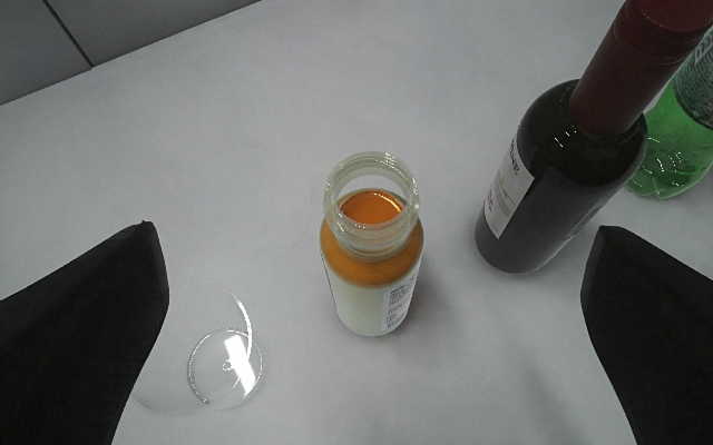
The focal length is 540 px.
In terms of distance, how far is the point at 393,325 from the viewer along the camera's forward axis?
14.23 inches

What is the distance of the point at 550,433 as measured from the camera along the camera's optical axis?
35.2cm

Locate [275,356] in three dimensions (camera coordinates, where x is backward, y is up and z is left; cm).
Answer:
(-37.5, -9.4, 5.7)

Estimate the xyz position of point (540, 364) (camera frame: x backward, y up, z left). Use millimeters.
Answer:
(-368, -98, -127)

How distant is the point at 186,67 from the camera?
0.472m

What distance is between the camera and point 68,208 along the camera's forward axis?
1.389 ft

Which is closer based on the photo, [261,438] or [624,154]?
[624,154]

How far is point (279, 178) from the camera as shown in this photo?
42.8 centimetres

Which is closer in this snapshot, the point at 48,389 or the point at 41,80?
the point at 48,389

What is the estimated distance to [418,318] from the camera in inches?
15.06

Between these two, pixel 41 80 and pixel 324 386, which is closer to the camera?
pixel 324 386

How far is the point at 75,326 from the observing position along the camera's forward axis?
9.0 centimetres

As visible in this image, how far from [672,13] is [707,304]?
138 millimetres

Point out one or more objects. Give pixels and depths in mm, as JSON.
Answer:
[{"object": "dark wine bottle", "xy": [589, 144], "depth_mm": 243}, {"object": "orange juice bottle", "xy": [361, 236], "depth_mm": 216}]

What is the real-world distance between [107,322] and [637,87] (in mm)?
201

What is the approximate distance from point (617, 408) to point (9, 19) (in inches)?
20.27

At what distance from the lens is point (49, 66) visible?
0.451 metres

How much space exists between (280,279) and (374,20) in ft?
0.831
